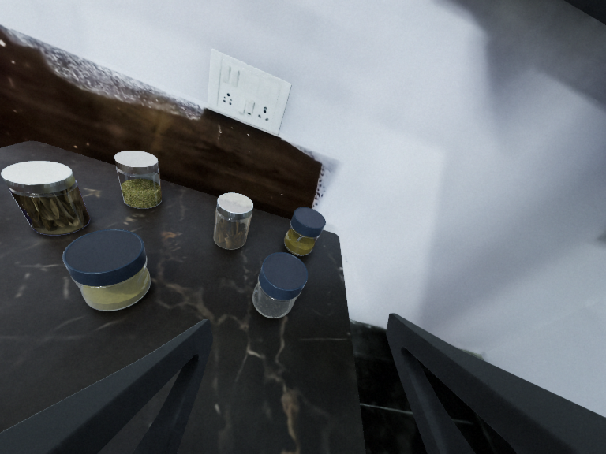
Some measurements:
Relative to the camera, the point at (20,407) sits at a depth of 9.4 inches.
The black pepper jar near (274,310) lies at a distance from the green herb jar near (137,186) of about 16.3 inches.
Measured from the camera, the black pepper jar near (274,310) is 15.1 inches away.
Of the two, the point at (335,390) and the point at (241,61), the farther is the point at (241,61).
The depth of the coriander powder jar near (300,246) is 21.2 inches.
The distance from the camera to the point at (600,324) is 39.1 inches.
